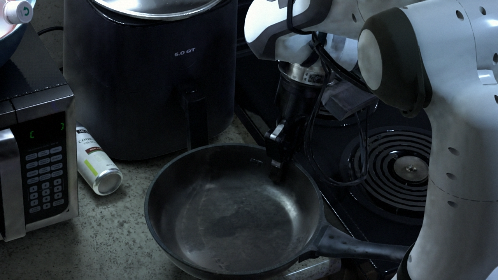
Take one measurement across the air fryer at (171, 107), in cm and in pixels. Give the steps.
True span ≈ 25.8 cm
Edge pixels: (82, 114), (234, 103)
Span in pixels = √((234 - 82)² + (114 - 103)²) = 152 px
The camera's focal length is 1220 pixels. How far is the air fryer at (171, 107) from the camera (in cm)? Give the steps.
Depth = focal length · true span / span in pixels = 1220 · 25.8 / 152 = 207.1 cm
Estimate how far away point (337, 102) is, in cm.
178.2
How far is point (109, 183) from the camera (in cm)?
198.4
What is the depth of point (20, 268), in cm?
186.5
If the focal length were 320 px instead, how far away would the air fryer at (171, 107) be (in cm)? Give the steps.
Depth = focal length · true span / span in pixels = 320 · 25.8 / 152 = 54.3 cm
